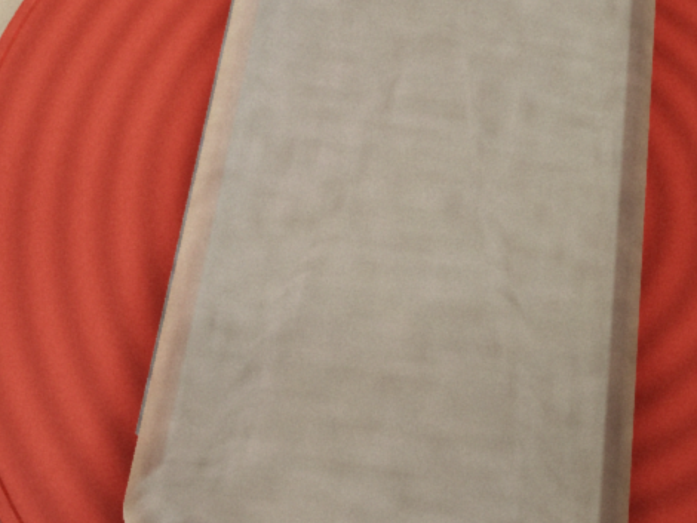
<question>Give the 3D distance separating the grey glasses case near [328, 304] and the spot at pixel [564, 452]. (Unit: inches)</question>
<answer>1.3</answer>
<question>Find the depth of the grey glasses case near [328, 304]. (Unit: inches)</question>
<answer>4.7</answer>
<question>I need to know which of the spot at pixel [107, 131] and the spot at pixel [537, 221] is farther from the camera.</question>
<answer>spot at pixel [107, 131]</answer>
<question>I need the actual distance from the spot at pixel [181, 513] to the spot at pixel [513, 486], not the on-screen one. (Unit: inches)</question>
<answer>1.5</answer>
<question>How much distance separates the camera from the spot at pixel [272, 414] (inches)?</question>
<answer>4.5</answer>
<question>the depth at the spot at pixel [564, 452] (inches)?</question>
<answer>4.5</answer>
